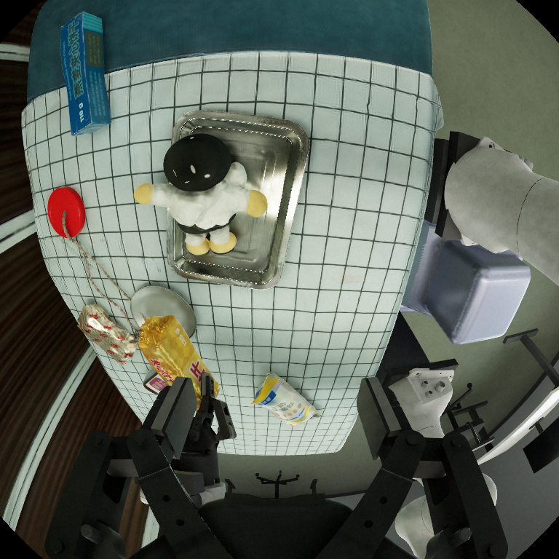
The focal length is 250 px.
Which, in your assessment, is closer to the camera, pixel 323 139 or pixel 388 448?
pixel 388 448

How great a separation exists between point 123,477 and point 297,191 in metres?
0.32

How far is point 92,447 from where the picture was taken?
0.201ft

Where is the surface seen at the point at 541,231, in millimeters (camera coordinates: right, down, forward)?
(265, -49, 152)

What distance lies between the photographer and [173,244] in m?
0.34

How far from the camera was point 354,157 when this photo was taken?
0.30 m

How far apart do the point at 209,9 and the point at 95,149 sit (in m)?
0.27

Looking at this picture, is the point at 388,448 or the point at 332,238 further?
the point at 332,238

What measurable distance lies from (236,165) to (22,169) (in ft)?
1.61

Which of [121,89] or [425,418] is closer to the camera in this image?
[121,89]

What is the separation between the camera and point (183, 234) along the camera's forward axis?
0.36 m

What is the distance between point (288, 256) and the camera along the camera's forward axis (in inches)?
14.91

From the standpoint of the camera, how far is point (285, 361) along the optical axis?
49.8 centimetres

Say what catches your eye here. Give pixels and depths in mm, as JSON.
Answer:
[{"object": "silver package", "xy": [116, 344], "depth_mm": 435}, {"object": "red disc", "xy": [73, 217], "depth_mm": 316}, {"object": "blue cookie box", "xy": [78, 78], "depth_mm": 182}, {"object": "plush toy", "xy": [193, 190], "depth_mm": 265}]

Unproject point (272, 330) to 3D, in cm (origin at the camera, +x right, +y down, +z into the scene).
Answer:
(-1.3, 9.4, 45.5)

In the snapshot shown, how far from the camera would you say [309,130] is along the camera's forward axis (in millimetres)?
287

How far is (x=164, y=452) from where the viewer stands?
0.08 m

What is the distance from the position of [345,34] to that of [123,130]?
1.107ft
